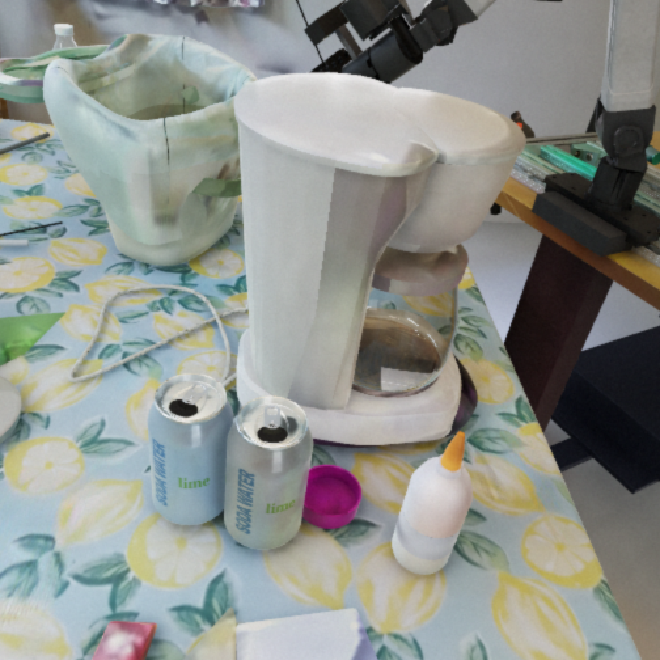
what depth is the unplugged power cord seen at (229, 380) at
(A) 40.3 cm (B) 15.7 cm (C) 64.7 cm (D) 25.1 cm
C

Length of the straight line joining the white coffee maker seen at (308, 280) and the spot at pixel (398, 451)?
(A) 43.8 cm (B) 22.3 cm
B

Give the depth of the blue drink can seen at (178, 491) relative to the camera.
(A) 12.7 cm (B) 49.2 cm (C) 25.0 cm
B

